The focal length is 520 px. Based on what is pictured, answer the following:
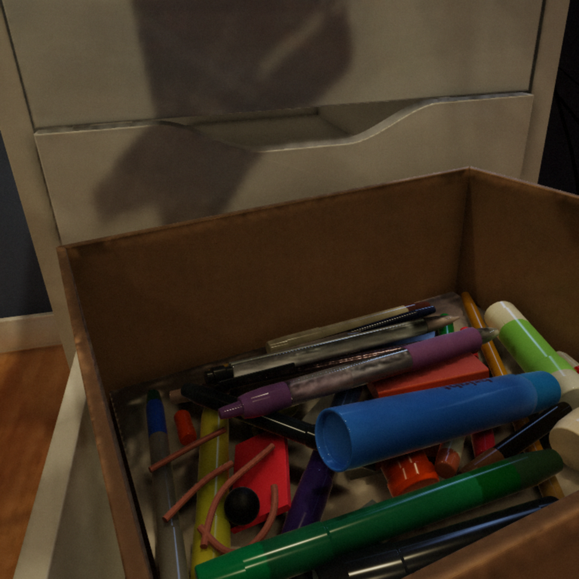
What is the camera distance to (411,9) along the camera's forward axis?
0.323 m

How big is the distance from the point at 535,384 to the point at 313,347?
98 millimetres

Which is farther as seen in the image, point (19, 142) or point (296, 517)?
point (19, 142)

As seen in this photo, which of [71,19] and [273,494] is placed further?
[71,19]

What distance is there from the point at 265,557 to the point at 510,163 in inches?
12.79

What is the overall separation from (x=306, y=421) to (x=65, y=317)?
0.704 ft

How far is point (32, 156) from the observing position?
1.034 ft

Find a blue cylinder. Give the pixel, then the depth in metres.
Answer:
(356, 440), 0.161 metres

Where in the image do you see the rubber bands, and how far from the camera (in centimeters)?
(212, 542), 17.0 centimeters

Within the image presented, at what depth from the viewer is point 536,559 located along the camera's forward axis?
0.316 ft

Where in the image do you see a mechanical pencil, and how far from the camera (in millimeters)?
[236,369], 234 millimeters

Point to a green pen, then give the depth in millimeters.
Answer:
(362, 534), 165 millimeters

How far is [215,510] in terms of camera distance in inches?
7.13

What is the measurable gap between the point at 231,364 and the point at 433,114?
224mm

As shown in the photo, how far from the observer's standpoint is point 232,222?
26.1cm

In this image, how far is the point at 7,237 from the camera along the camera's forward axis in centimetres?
105.9

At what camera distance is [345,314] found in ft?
1.035

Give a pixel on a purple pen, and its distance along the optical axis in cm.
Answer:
[261,405], 20.8 cm

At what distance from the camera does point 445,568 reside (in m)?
0.091

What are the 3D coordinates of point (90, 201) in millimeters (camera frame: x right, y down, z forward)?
(-124, -55, 326)

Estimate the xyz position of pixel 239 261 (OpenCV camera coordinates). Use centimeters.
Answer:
(-2.6, -1.4, 27.1)

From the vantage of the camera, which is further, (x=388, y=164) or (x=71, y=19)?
(x=388, y=164)
